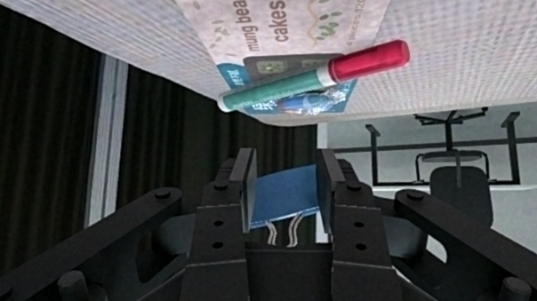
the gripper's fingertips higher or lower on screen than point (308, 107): Lower
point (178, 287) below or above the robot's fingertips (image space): Below
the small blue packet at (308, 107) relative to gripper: Right 1.9 centimetres / up 0.1 centimetres / forward 12.2 centimetres
